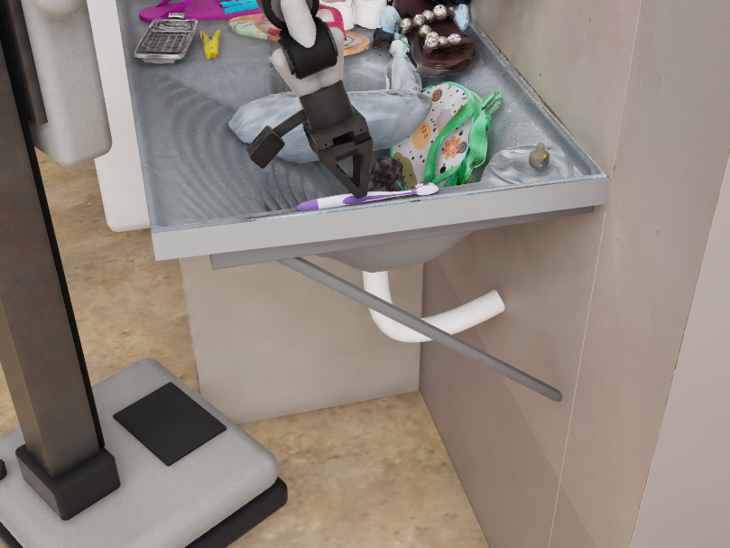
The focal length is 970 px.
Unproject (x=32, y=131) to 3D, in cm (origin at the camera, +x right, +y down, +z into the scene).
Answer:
(-51.6, -22.1, 152.8)

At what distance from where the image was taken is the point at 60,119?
145.9 cm

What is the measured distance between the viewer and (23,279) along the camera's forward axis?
5.152 ft

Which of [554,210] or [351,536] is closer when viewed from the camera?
[554,210]

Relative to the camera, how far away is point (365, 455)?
2.24 meters

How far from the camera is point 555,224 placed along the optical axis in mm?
1433

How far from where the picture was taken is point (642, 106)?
1132 mm

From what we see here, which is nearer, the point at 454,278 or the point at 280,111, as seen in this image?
the point at 280,111

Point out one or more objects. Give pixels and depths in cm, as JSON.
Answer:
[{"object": "grey plastic grid", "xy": [159, 48], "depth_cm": 158.5}]

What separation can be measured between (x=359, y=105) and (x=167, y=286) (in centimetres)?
144.7

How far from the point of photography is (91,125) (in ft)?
4.91

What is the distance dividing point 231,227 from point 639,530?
69.4 cm

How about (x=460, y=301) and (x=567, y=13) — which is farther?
(x=460, y=301)

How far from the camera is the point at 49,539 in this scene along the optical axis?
180.6cm

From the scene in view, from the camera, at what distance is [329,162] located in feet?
3.82

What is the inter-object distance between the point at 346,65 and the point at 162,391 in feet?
2.88

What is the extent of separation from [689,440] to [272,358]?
118.2cm

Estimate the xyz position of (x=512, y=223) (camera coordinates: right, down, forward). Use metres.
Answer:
(0.194, -0.066, 1.275)
